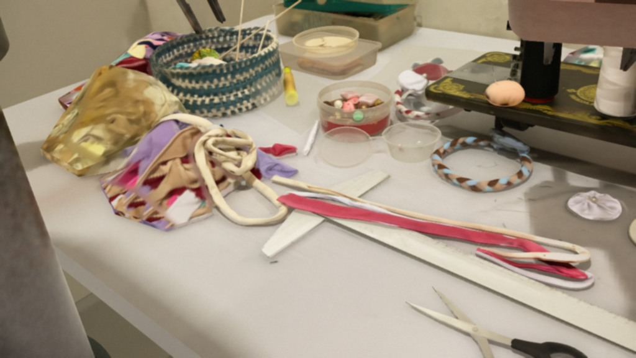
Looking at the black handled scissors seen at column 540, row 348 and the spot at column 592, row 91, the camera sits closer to the black handled scissors seen at column 540, row 348.
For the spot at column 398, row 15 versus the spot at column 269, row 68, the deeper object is the spot at column 398, row 15.
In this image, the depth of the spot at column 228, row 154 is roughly 28.0 inches.
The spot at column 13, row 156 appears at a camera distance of 12.2 inches.
